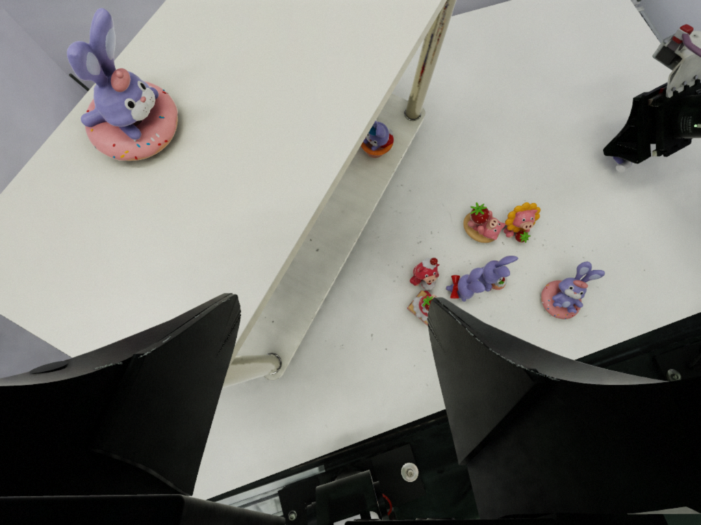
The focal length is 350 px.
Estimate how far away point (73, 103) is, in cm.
61.7
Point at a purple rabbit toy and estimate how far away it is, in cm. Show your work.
Location: (569, 301)
Edges: (550, 315), (587, 261)
Span in pixels = √((587 − 550)² + (315 − 261)²) = 65 px
Real span ≈ 10.4 cm
Distance = focal length × real span / span in pixels = 350 × 10.4 / 65 = 56.0 cm
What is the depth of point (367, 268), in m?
0.593
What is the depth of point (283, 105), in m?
0.267
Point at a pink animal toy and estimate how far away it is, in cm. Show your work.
Location: (515, 218)
Edges: (508, 213), (533, 226)
Span in pixels = √((533 − 508)² + (226 − 213)²) = 28 px
Real span ≈ 4.4 cm
Distance = focal length × real span / span in pixels = 350 × 4.4 / 28 = 55.0 cm
